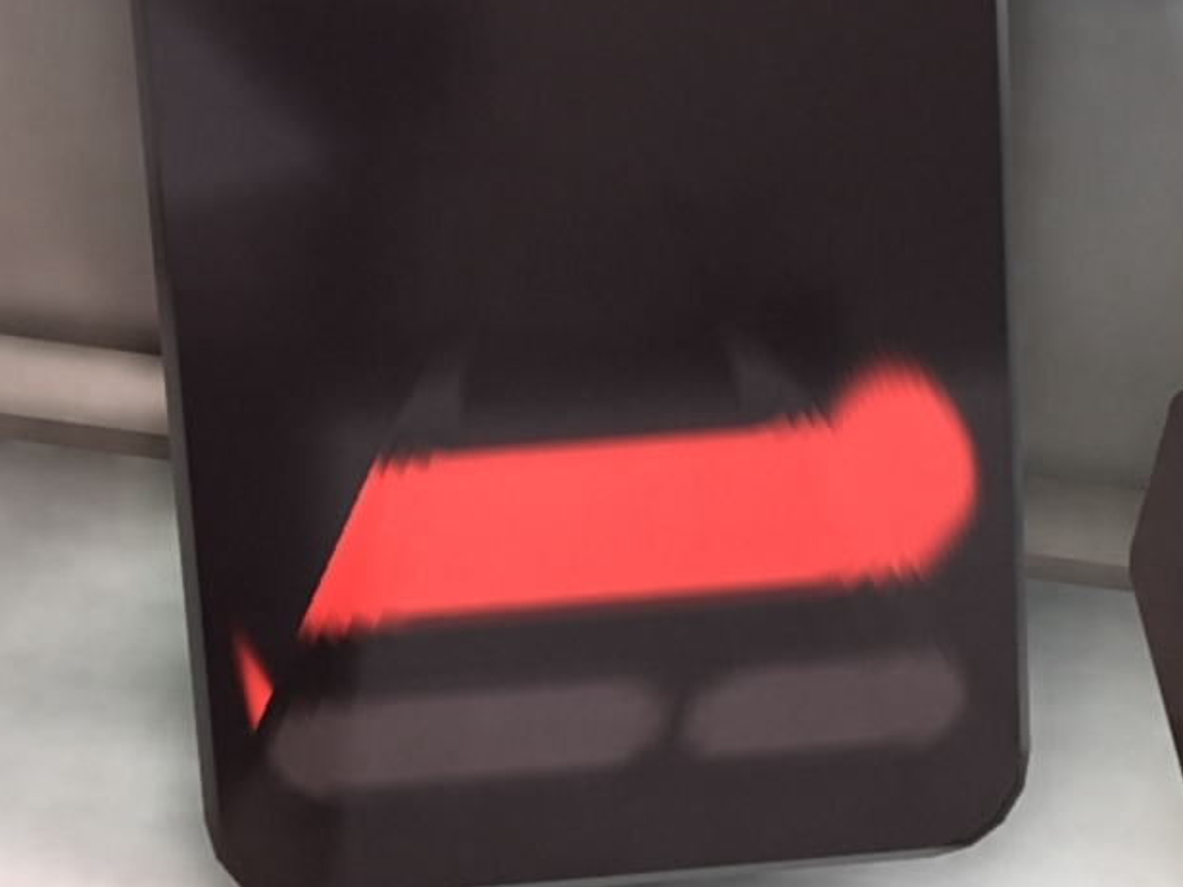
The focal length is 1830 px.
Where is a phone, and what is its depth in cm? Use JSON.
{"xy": [726, 18], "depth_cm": 14.9}
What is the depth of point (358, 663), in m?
0.15
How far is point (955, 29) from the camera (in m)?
0.15
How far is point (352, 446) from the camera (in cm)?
15.2
